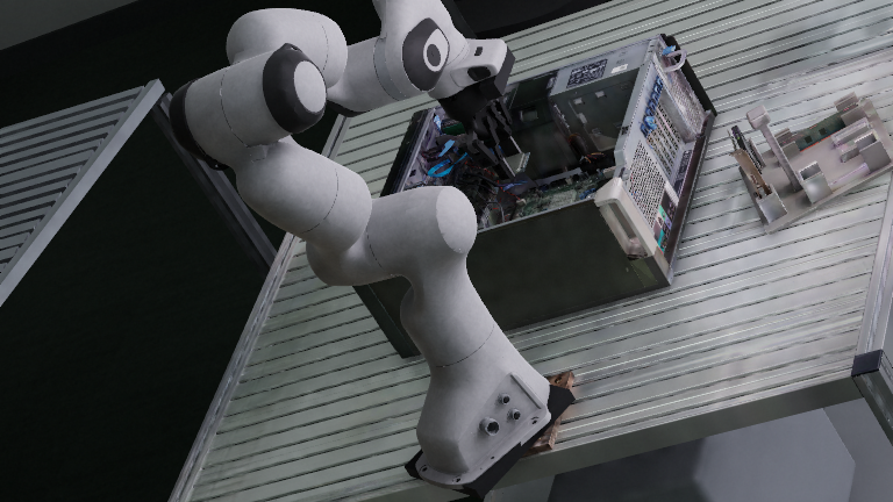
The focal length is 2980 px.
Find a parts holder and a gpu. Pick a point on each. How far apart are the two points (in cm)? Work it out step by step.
Parts holder: at (808, 173), depth: about 427.9 cm
Gpu: at (758, 185), depth: about 426.4 cm
Gap across the image: about 7.5 cm
Depth gap = 427.9 - 426.4 = 1.5 cm
Distance = sqrt(gap across the image^2 + depth gap^2) = sqrt(7.5^2 + 1.5^2) = 7.6 cm
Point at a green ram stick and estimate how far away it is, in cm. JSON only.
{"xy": [829, 123], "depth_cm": 437.4}
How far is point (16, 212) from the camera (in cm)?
569.0
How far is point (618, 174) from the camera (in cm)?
429.7
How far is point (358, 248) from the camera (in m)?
4.006
